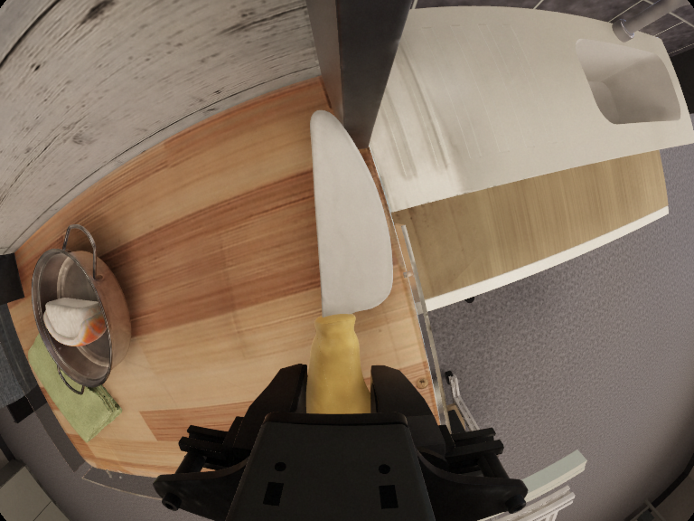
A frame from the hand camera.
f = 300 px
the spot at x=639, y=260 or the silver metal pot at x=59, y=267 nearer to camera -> silver metal pot at x=59, y=267
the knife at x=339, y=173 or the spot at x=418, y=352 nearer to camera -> knife at x=339, y=173
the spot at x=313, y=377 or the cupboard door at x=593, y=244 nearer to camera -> spot at x=313, y=377
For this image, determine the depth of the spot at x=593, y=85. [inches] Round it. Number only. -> 9
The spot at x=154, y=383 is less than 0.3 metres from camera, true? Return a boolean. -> true
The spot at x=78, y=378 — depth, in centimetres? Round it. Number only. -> 14
